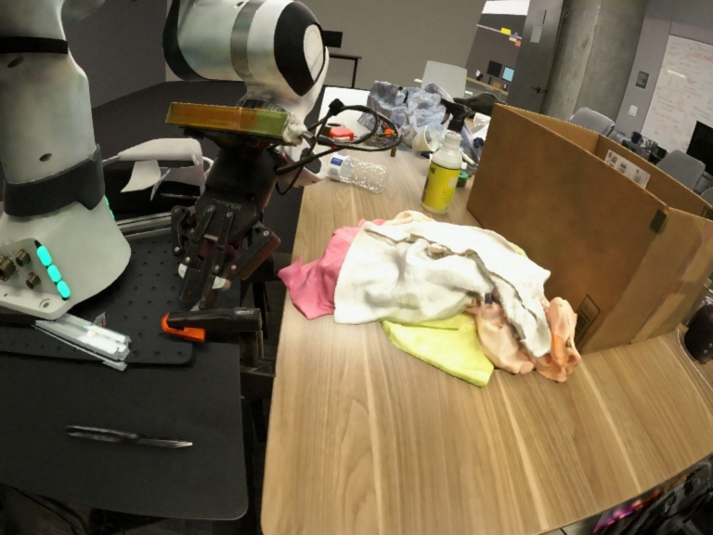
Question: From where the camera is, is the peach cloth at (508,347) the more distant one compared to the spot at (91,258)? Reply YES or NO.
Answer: YES.

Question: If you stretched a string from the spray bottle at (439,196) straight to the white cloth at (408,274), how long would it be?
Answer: About 360 millimetres.

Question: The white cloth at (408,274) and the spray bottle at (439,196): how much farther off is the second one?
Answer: About 301 millimetres.

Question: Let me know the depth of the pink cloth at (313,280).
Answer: About 481 millimetres.

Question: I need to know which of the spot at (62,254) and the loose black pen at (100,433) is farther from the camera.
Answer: The spot at (62,254).

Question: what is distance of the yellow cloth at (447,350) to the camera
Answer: About 426 millimetres.

